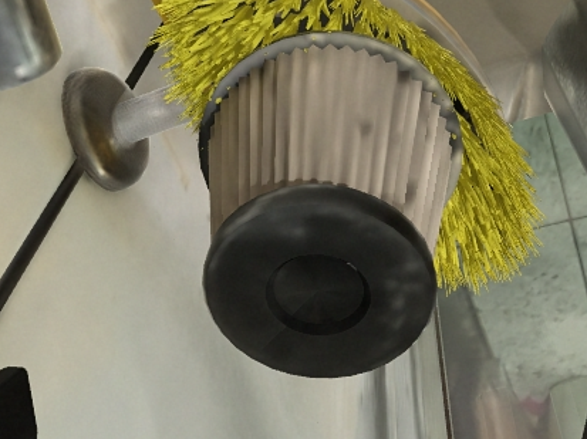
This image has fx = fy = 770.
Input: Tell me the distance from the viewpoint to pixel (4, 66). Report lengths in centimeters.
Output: 8.7 cm.
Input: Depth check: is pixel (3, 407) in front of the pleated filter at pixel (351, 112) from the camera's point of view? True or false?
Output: True.
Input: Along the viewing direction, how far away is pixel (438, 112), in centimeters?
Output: 19.3 cm.
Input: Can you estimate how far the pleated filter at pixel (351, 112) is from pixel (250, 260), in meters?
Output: 0.041 m.
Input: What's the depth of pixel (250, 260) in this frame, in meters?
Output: 0.157 m.
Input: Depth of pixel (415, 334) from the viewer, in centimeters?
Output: 16.5 cm.
